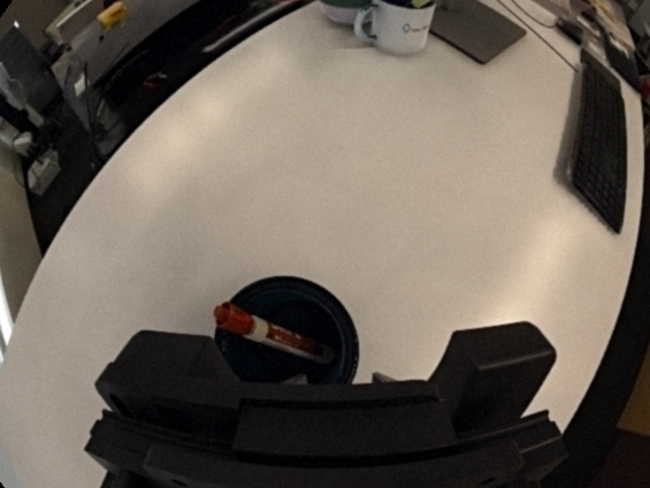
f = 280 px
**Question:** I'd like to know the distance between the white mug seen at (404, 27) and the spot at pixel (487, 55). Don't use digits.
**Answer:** One hundred seventy-six millimetres.

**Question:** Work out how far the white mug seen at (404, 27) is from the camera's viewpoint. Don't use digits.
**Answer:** Three hundred seventeen millimetres.

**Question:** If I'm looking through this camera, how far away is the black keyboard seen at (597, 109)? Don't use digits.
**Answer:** Three hundred fourteen millimetres.

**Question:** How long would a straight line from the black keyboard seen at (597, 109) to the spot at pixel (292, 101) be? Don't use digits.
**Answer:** Five hundred fifty-nine millimetres.

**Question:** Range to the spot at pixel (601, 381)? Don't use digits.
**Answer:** Eight hundred eighty-two millimetres.

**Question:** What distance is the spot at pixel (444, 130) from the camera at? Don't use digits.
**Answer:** Three hundred thirty millimetres.

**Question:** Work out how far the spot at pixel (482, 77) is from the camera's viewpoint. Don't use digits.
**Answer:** Three hundred fifty-nine millimetres.

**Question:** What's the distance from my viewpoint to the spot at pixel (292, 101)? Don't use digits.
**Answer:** Three hundred fifty-three millimetres.

